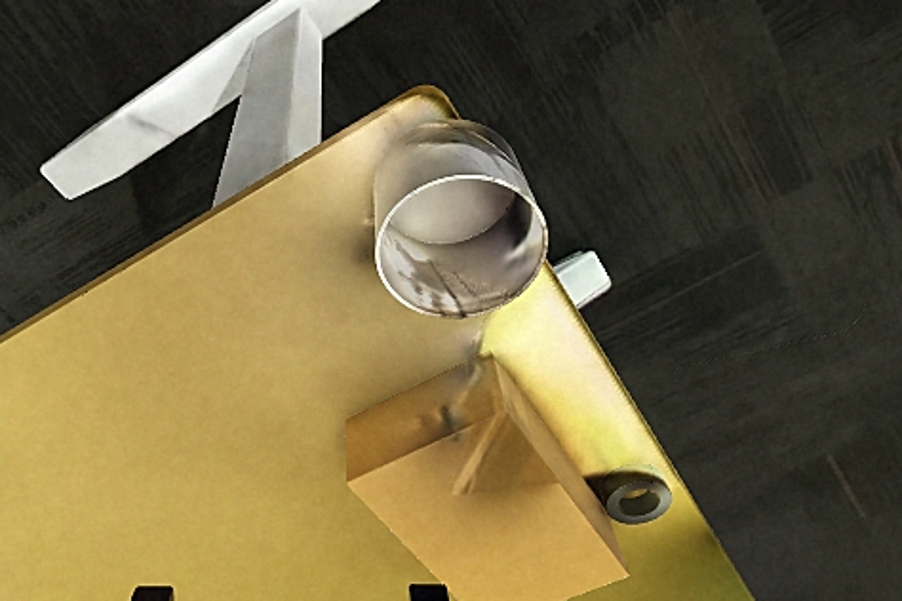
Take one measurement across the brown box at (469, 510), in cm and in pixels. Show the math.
Physical span: about 13.5 cm
Edges: (413, 551), (559, 445)
Apparent span = sqrt((559 - 413)^2 + (551 - 445)^2) = 180 px
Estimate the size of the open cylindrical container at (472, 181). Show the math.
Physical span: about 11.4 cm
Edges: (457, 120), (463, 317)
Apparent span = sqrt((463 - 457)^2 + (317 - 120)^2) = 197 px
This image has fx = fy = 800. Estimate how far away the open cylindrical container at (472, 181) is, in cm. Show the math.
Depth = focal length * physical span / apparent span = 800 * 11.4 / 197 = 46.3 cm
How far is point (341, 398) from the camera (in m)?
0.60
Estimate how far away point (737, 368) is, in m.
1.45
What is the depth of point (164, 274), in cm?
53.7
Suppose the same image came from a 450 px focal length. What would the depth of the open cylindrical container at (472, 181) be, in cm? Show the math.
Depth = focal length * physical span / apparent span = 450 * 11.4 / 197 = 26.0 cm
